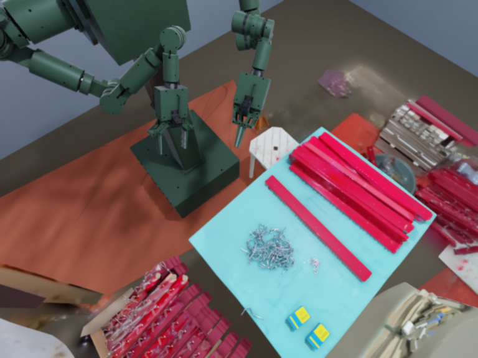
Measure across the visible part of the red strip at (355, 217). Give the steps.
True size ≈ 45.4 cm
Endpoints: (290, 165), (396, 250)
Apparent size = √((396 - 290)² + (250 - 165)²) = 136 px
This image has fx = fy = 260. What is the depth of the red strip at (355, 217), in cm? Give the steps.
Depth = focal length × true size / apparent size = 260 × 45.4 / 136 = 86.8 cm
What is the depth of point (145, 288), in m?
1.03
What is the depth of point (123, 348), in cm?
98.6
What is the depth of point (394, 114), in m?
1.94
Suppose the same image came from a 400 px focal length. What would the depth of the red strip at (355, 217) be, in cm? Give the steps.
Depth = focal length × true size / apparent size = 400 × 45.4 / 136 = 133.5 cm
